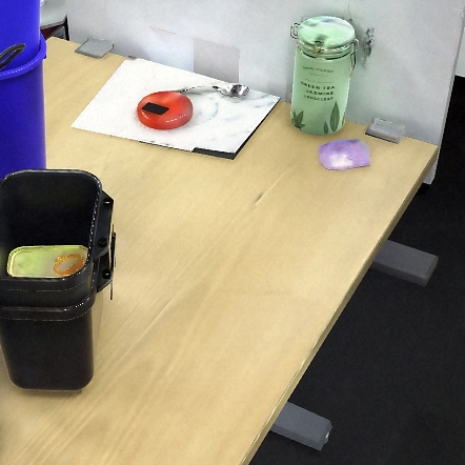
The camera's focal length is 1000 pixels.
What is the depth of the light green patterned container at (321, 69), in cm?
155.6
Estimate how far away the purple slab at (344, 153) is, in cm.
152.0
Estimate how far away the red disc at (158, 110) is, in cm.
161.4
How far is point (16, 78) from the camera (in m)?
1.210
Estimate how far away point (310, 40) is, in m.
1.479
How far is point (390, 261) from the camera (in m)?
2.390
